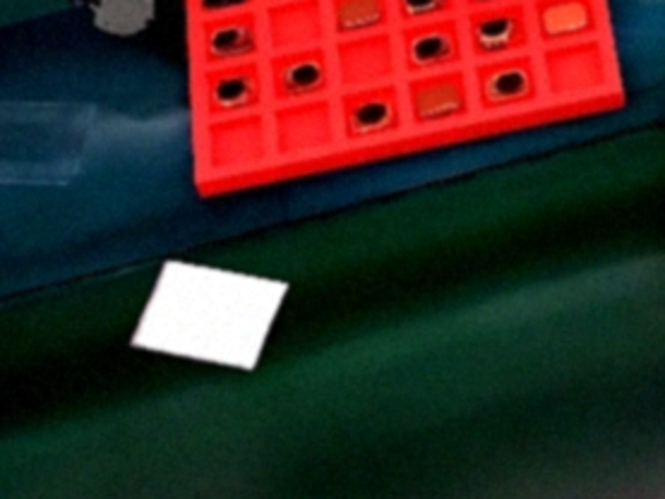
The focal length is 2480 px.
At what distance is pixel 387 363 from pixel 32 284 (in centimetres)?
35.5

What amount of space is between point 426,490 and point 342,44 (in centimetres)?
48.5

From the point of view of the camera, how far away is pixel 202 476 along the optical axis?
2150 mm

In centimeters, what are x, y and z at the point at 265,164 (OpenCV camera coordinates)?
(-6.2, -7.9, 229.5)

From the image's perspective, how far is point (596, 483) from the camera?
2.068 meters

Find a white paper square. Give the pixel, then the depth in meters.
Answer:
(178, 305), 2.255 meters

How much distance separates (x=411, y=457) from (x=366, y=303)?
0.552ft

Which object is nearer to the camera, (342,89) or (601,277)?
(601,277)

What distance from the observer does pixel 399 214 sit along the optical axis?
2.269 m

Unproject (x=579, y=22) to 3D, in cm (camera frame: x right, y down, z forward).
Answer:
(23.1, -21.2, 231.9)

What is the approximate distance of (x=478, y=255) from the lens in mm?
2225

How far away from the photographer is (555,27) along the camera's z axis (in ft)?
7.618

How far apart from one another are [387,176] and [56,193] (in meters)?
0.320

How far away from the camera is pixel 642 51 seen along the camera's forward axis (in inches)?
91.02

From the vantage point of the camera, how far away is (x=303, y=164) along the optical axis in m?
2.294

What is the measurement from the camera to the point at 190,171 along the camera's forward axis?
7.673 feet
